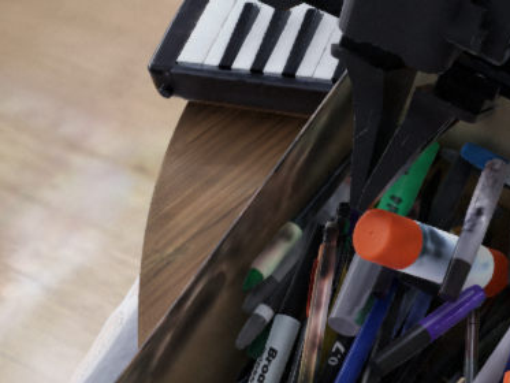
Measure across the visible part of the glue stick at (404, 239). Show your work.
Real size ≈ 2.6 cm
Opposite edges: (394, 269), (411, 219)
Size in the image = sqrt((411 - 394)^2 + (269 - 219)^2) = 53 px
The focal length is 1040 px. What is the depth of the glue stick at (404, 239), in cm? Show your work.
Distance = focal length * real size / size in the image = 1040 * 2.6 / 53 = 51.0 cm
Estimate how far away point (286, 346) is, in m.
0.528
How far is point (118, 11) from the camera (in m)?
2.204
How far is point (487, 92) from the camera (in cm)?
45.7
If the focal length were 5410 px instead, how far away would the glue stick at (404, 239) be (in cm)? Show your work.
Distance = focal length * real size / size in the image = 5410 * 2.6 / 53 = 265.4 cm
